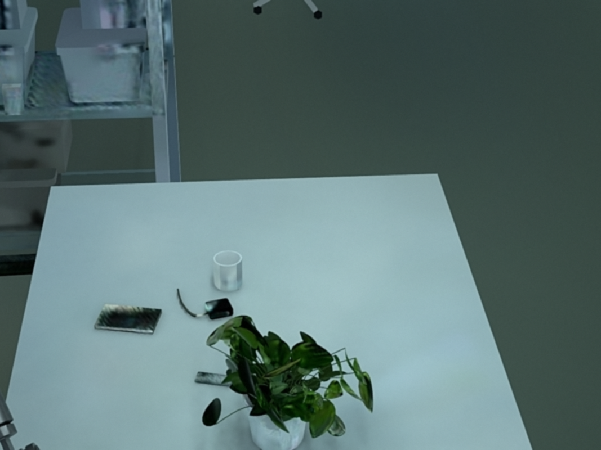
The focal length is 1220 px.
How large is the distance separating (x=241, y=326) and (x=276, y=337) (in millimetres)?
136

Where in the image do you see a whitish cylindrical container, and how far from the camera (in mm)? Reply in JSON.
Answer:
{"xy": [232, 277], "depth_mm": 3302}

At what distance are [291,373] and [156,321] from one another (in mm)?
581

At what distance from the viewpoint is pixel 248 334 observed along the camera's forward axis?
8.649 feet

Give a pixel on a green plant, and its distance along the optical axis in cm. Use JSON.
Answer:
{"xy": [278, 402], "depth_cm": 266.4}

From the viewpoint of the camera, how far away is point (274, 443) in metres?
2.753

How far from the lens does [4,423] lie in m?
2.324

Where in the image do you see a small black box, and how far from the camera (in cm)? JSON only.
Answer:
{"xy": [213, 311], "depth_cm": 319.9}

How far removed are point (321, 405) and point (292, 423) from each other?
0.390 feet

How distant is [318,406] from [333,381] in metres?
0.064

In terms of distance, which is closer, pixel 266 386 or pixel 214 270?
pixel 266 386

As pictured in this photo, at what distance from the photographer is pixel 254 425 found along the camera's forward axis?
2.754 meters

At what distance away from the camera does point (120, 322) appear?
3182 millimetres

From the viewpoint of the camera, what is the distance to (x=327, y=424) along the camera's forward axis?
8.754 feet

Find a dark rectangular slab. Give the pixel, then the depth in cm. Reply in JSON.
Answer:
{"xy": [118, 321], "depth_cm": 318.4}

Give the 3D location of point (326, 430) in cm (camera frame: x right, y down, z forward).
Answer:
(5.7, 45.1, 267.1)

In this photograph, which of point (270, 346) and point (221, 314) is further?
point (221, 314)

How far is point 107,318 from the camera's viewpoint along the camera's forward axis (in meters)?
3.197

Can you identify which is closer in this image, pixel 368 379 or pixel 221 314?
pixel 368 379

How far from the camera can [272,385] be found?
2.642m

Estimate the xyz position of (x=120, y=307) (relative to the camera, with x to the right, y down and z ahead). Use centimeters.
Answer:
(-48.0, 22.0, 323.9)
